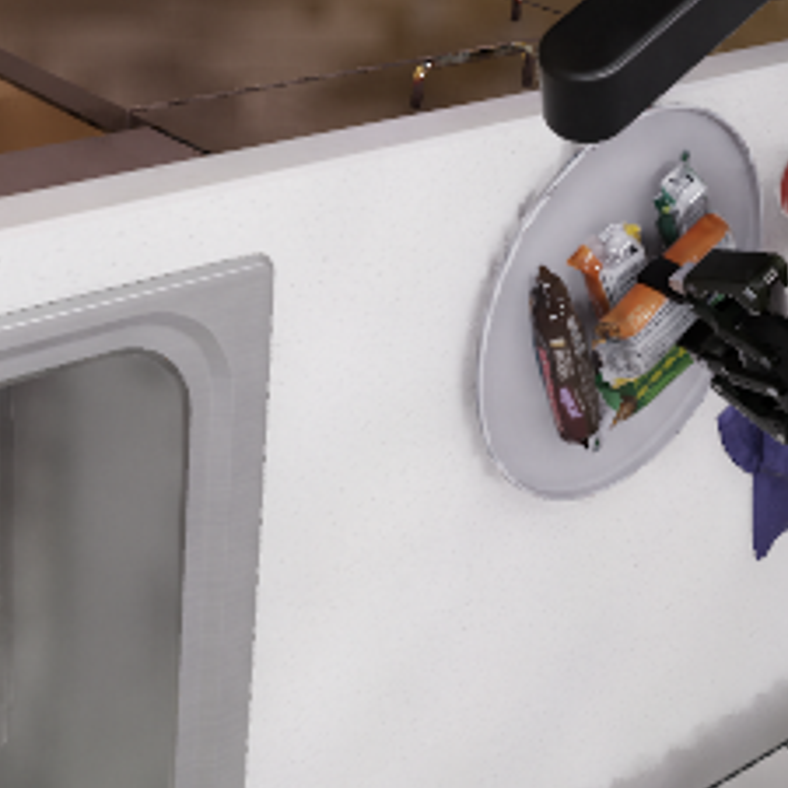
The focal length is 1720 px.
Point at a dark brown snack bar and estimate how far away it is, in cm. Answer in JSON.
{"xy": [576, 383], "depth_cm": 105.4}
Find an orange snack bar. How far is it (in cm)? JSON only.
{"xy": [646, 316], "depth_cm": 100.3}
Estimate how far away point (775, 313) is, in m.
0.941
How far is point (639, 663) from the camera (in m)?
1.278
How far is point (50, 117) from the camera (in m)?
1.118
